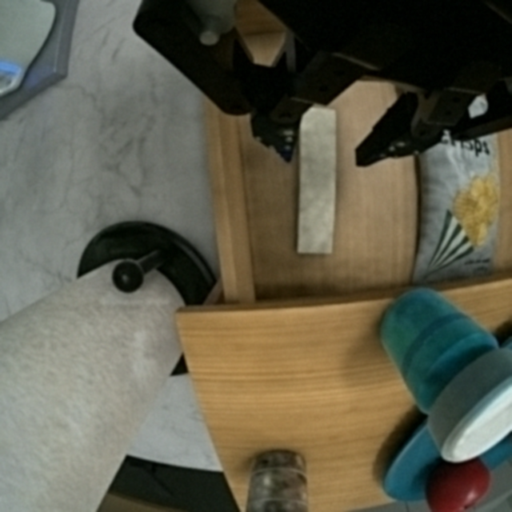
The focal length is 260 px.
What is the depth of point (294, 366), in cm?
13.9
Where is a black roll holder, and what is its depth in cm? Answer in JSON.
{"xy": [169, 259], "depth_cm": 27.5}
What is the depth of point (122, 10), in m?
0.206
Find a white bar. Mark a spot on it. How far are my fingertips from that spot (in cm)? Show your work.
Where the fingertips would meet: pixel (323, 155), depth ~ 16.7 cm
White bar: pixel (322, 131), depth ~ 19.1 cm
Ahead = object depth - fingertip depth = 19.1 - 16.7 = 2.4 cm
Right of the fingertips ~ 0.8 cm
Down from the fingertips ~ -3.2 cm
Total distance = sqrt(ahead**2 + right**2 + down**2) = sqrt(2.4**2 + 0.8**2 + (-3.2)**2) = 4.1 cm
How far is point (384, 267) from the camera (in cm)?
22.6
